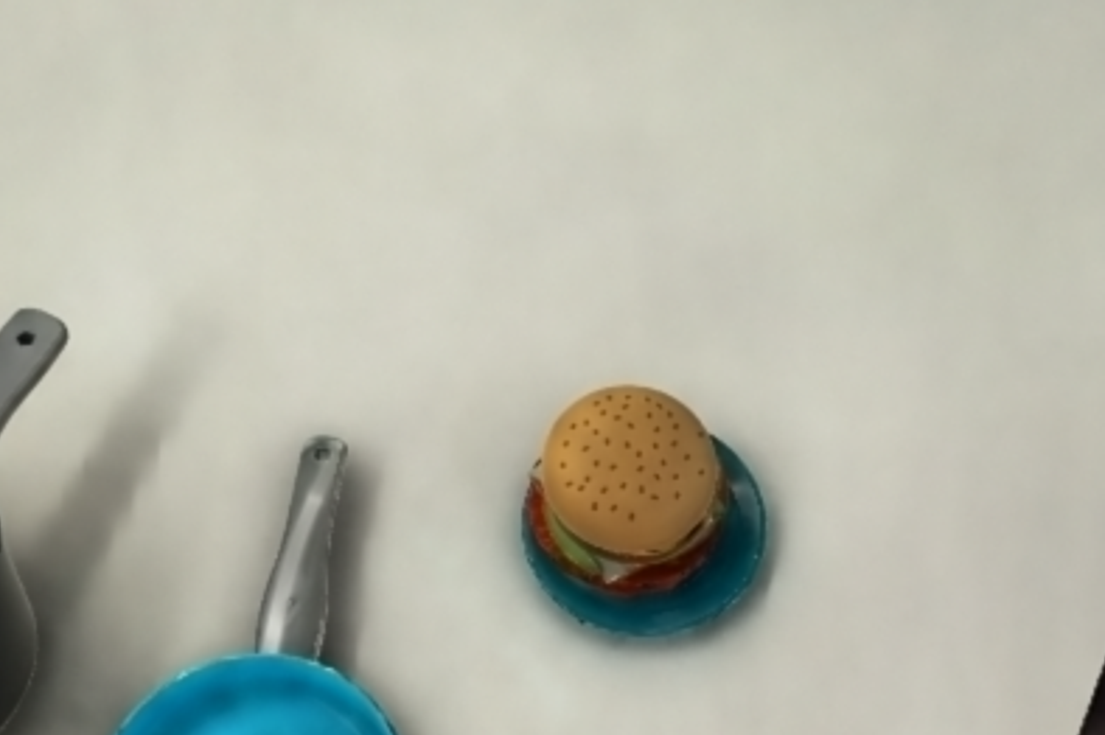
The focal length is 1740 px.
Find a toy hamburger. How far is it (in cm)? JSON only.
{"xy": [657, 486], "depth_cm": 65.1}
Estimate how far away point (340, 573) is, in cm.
70.1
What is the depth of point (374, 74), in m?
0.803
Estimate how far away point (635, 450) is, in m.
0.653
